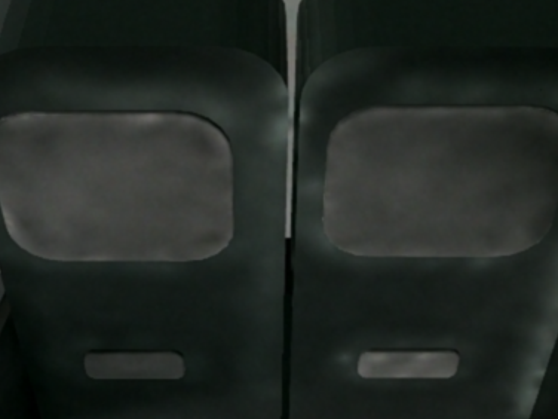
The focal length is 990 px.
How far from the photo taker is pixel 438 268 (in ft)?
0.34

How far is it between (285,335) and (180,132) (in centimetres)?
3.6

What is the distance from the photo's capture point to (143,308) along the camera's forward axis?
108 millimetres

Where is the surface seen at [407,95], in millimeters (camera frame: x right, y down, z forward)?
(11, -10, 88)

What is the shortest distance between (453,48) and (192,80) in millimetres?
22

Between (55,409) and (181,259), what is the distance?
3.3 centimetres

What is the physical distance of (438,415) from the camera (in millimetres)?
124

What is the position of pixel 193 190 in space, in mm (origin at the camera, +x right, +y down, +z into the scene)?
(-8, -2, 95)

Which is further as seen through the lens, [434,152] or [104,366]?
[104,366]

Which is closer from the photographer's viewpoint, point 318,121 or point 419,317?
point 318,121

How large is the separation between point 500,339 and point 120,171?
0.05 m

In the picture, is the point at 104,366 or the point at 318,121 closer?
the point at 318,121

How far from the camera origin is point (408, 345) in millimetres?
113

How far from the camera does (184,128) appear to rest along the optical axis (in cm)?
8.9

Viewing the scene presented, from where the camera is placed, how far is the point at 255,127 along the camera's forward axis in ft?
0.29

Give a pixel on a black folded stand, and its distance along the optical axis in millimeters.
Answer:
(135,340), 112 millimeters

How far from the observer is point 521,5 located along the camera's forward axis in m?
0.09

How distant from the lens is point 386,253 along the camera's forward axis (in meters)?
0.10
